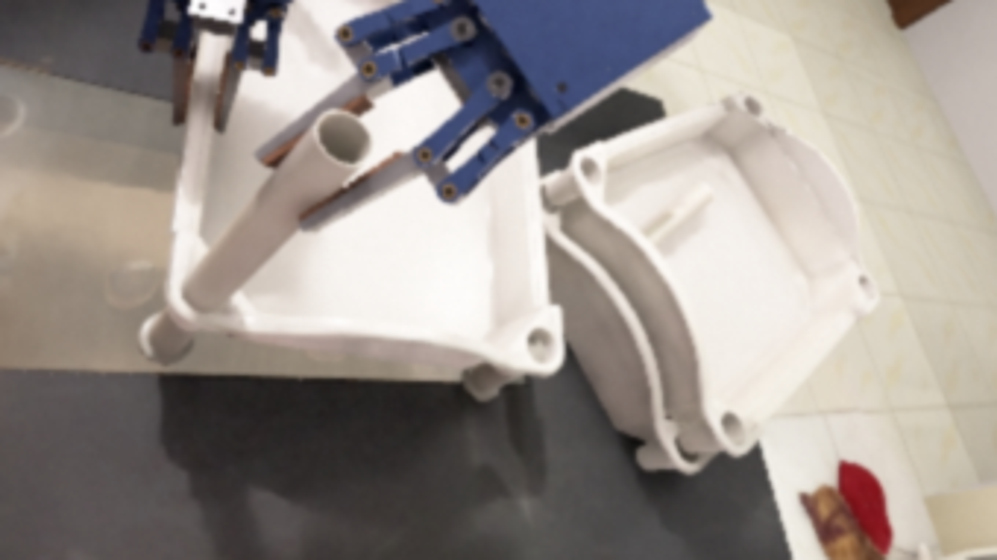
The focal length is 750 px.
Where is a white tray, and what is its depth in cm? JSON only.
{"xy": [752, 300], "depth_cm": 81.9}
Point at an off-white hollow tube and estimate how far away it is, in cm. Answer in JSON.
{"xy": [212, 280], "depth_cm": 39.4}
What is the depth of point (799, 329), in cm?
83.7
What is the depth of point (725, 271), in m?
0.816
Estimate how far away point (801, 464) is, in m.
1.510
